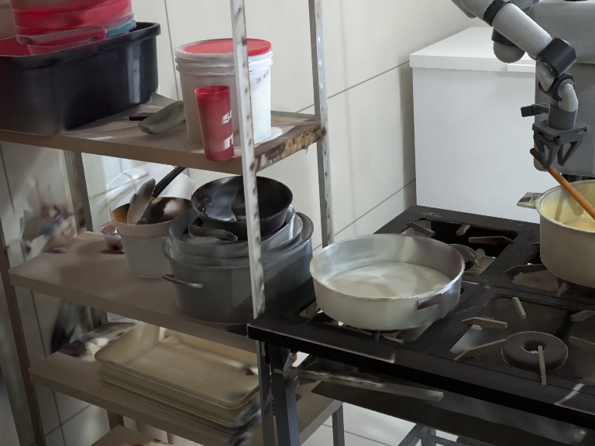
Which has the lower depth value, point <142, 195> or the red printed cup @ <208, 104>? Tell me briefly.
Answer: The closer one is the red printed cup @ <208, 104>.
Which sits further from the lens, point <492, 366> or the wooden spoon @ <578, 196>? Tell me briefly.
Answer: The wooden spoon @ <578, 196> is further away.
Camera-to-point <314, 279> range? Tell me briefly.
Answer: I'd estimate 1.64 m.
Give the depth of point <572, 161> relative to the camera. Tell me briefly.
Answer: 2.06 m from the camera.
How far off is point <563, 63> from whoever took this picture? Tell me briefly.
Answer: Roughly 1.70 m from the viewpoint.
